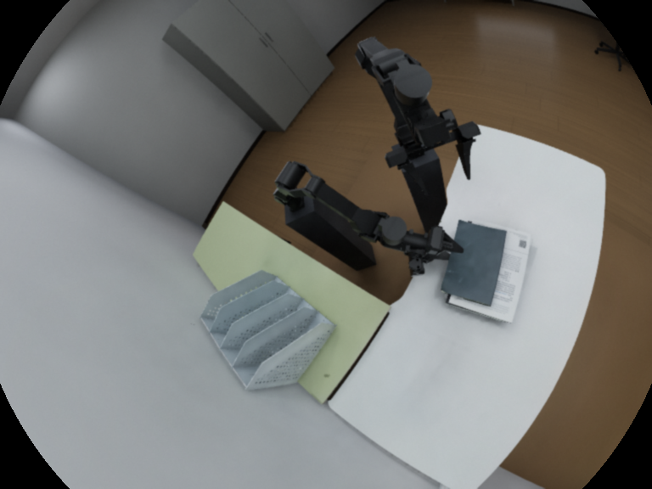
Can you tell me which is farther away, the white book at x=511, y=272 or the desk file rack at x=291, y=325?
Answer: In this photo, of the white book at x=511, y=272 and the desk file rack at x=291, y=325, the more distant one is the desk file rack.
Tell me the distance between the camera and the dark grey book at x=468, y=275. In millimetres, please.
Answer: From the viewpoint of this photo, the dark grey book at x=468, y=275 is 564 mm away.
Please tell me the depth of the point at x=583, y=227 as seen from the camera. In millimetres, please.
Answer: The camera sees the point at x=583, y=227 at a depth of 450 mm.
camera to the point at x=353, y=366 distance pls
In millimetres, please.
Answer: The point at x=353, y=366 has a depth from the camera of 688 mm.
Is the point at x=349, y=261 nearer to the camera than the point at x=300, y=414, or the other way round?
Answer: Between the point at x=300, y=414 and the point at x=349, y=261, the one more in the foreground is the point at x=300, y=414.
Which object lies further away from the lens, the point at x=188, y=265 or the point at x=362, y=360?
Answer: Seen from the camera, of the point at x=188, y=265 and the point at x=362, y=360 the further one is the point at x=188, y=265.
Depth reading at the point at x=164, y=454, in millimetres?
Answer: The point at x=164, y=454 has a depth from the camera of 233 mm.
